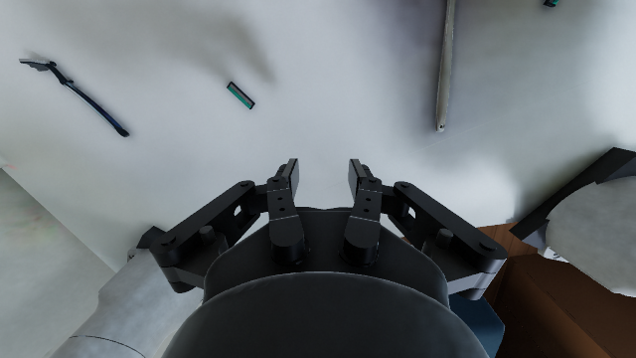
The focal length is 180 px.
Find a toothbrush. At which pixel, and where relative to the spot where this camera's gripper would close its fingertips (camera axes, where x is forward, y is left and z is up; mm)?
(445, 61), offset (56, -143, 130)

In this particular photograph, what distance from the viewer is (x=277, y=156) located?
0.944ft

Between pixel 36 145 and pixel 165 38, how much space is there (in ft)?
0.994

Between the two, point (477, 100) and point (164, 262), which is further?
point (477, 100)

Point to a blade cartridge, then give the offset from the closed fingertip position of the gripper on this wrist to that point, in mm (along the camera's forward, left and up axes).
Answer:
(235, 90), offset (85, 114, 109)

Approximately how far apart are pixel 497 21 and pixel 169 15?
0.369 m

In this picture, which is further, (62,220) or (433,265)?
(62,220)

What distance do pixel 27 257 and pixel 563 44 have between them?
96.9 centimetres

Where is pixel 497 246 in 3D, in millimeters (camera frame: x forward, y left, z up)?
(70, -68, -25)

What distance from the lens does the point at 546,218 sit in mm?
291

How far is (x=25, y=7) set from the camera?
21.6cm

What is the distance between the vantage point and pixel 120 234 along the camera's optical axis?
38.3 centimetres

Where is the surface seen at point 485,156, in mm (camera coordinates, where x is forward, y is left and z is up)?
(273, -247, 33)

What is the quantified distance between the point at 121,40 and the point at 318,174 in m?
0.300

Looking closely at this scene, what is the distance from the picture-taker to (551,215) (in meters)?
0.285

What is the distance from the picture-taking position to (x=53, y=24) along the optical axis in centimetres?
22.2

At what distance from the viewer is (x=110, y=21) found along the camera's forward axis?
0.717 feet

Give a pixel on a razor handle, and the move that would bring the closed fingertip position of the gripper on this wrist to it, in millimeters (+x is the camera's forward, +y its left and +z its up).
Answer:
[101,111], offset (102, 309, 88)

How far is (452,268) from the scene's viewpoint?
70 mm
